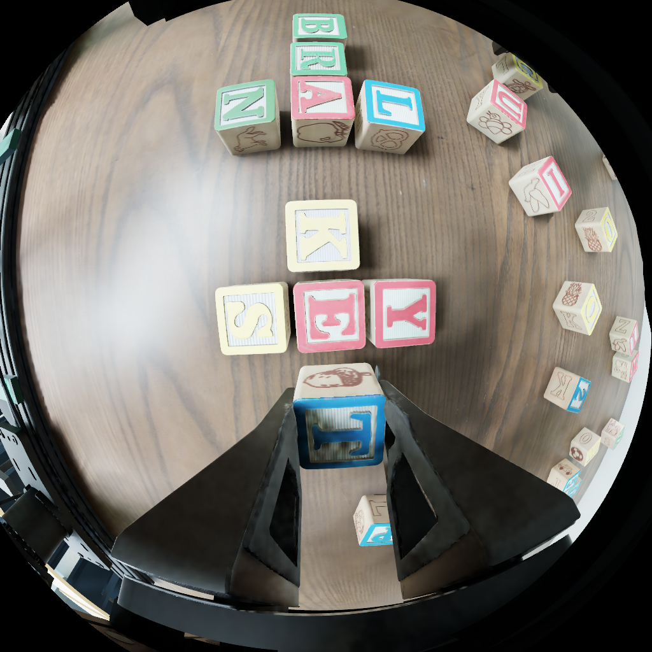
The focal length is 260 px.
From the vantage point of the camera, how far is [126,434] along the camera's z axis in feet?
0.478

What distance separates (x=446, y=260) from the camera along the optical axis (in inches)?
5.50

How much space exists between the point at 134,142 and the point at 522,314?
29.2 centimetres

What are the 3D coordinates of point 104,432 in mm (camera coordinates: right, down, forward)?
(-178, 85, 144)

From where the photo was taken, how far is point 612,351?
174mm

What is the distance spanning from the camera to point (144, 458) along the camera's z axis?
0.150m

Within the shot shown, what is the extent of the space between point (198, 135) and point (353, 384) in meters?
0.160

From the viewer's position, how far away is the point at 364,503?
16.0 cm

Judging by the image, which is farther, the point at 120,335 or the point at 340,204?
the point at 120,335

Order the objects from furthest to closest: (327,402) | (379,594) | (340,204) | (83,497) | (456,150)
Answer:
1. (379,594)
2. (83,497)
3. (456,150)
4. (340,204)
5. (327,402)

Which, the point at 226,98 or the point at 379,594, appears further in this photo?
the point at 379,594

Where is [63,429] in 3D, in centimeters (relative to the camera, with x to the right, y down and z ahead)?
(-24.2, 9.6, 14.1)

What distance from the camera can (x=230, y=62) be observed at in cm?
10.3

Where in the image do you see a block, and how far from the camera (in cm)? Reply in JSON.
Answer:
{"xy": [262, 319], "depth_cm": 10.9}

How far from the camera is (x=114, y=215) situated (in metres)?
0.118

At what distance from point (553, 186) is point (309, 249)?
0.164 metres

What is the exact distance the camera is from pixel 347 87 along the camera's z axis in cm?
8.9
